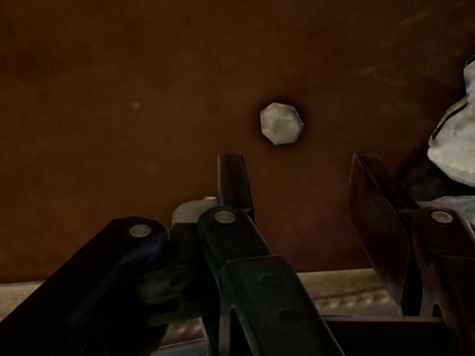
Q1. How much up-down offset separates the spot at pixel (303, 53) from the TCP's approach line in the tool frame? Report lengths in cm. Round it.
A1. up by 3 centimetres

Q2. Should the TCP slide left or right to align with the spot at pixel (197, 178)?
A2. left

Q3. I need to line up with the spot at pixel (303, 53). How far sideways? Report lengths in cm. Round it.
A3. right by 1 centimetre

Q4. Distance the end effector must still advance to draw even with the spot at pixel (197, 178)? Report lengths in cm. Round it.
A4. 4 centimetres

